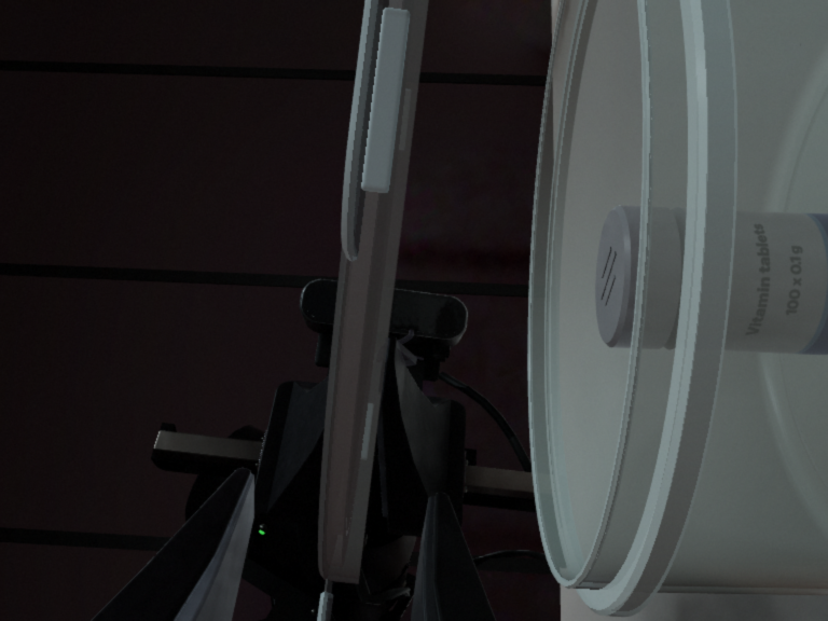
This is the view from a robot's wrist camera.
fingertip plane to the surface at (427, 350) (m): 0.23
the surface at (309, 549) sideways correction (m): left 0.05
L/R of the surface at (605, 311) w.r.t. gripper: right
